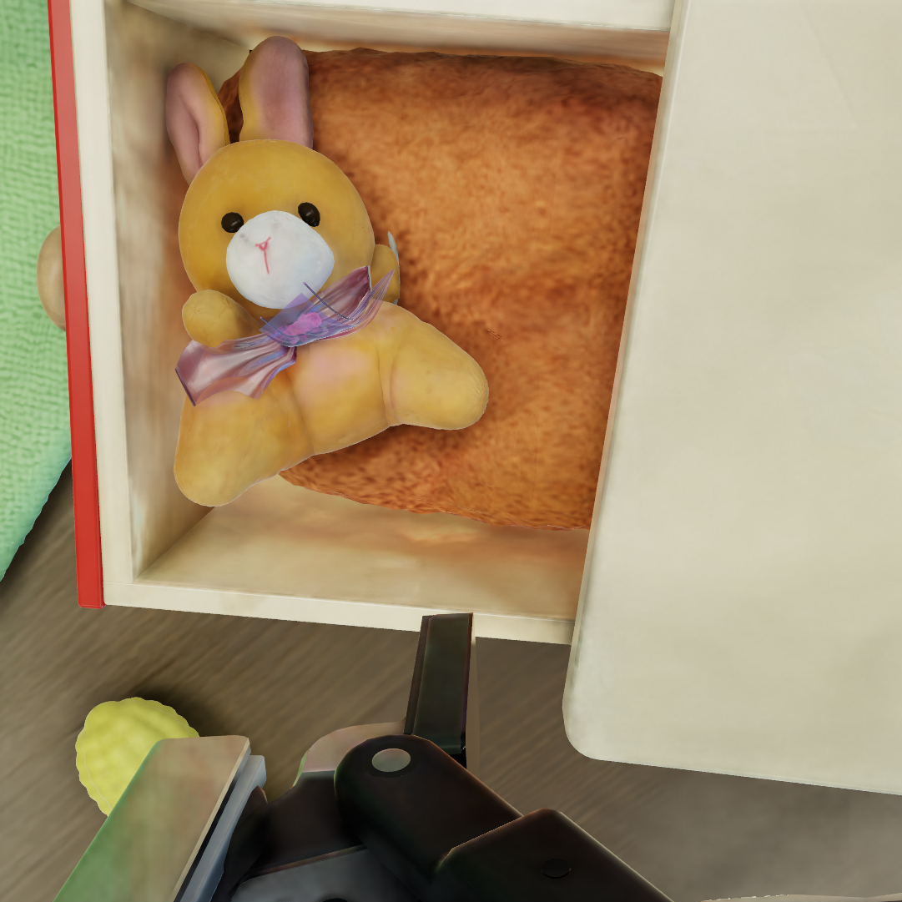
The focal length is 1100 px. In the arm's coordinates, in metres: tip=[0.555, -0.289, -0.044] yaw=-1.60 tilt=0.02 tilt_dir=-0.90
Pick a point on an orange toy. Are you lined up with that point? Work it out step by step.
Orange toy: at (274, 285)
Where the gripper would land: (687, 578)
Offset right in the image ≈ -0.069 m
Offset up in the image ≈ 0.051 m
Image right, in the arm's axes = (cos(yaw), sin(yaw)) = (cos(-1.60), sin(-1.60)) = (-0.029, -1.000)
Image up, in the arm's axes = (-sin(yaw), cos(yaw)) = (1.000, -0.029)
Move = offset right × image right + offset up × image up = -0.069 × (-0.029, -1.000) + 0.051 × (1.000, -0.029) = (0.053, 0.068) m
New position = tip + move = (0.555, -0.289) + (0.053, 0.068) = (0.608, -0.221) m
Distance to move = √(0.053² + 0.068²) = 0.086 m
Lined up (within 0.02 m)? 0.086 ≥ 0.02, so no
